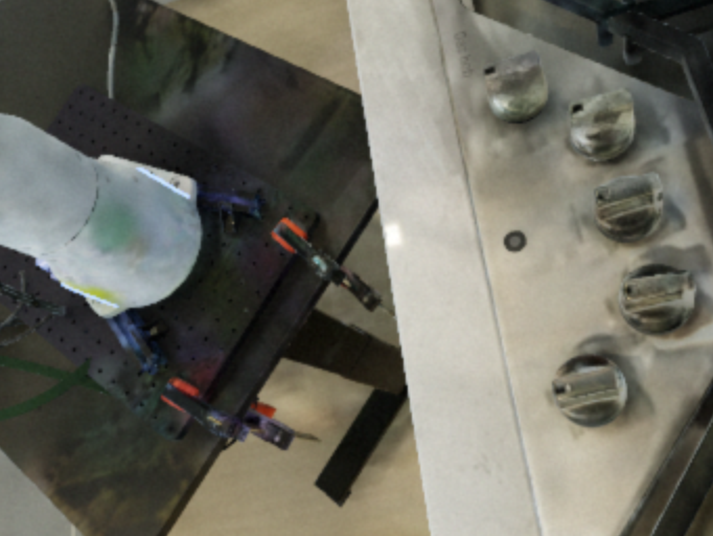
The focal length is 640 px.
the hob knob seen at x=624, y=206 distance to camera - 0.389 meters.
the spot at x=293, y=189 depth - 0.779 meters.
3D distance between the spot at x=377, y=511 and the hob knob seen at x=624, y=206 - 1.132 meters.
